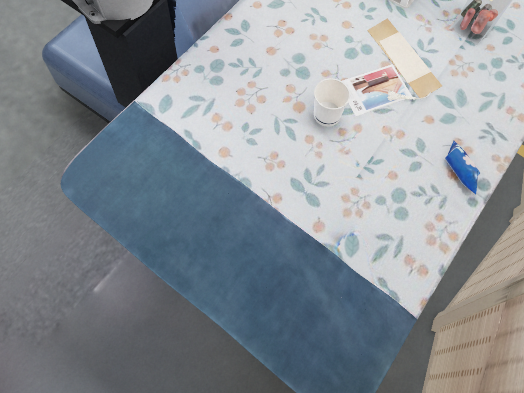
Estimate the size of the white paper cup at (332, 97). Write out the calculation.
Actual size ≈ 10.0 cm
Opposite edges: (332, 79), (332, 126)
Size in the image = 126 - 79 = 47 px
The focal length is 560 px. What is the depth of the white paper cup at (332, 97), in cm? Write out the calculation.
Depth = focal length * actual size / size in the image = 560 * 10.0 / 47 = 119.1 cm
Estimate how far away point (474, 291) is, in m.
1.531
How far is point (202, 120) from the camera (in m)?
1.167
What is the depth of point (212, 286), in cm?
100.6
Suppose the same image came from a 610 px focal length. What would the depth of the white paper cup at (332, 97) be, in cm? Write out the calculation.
Depth = focal length * actual size / size in the image = 610 * 10.0 / 47 = 129.8 cm
